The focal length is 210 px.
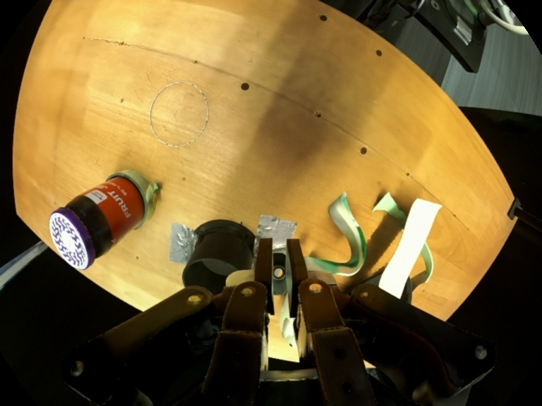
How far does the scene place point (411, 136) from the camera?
22.9 cm

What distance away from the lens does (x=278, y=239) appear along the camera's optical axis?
279 mm

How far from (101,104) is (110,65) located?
0.188 feet

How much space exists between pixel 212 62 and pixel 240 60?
0.032m

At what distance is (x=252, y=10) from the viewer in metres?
0.178

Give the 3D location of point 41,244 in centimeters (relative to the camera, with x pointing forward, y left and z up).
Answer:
(39.8, 75.9, -13.7)

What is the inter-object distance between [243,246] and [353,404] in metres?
0.232

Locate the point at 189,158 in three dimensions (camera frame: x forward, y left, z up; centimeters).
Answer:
(24.1, 9.9, 5.4)

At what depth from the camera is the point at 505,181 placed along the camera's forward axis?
245 mm

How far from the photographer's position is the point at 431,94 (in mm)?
207

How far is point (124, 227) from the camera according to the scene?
0.196 metres

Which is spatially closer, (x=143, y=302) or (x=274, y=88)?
(x=274, y=88)

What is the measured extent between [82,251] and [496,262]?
83.5cm

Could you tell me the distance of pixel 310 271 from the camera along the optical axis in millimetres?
88

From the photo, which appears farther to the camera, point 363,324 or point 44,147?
point 44,147

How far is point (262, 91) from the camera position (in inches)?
8.49

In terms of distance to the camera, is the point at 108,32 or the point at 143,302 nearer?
the point at 108,32
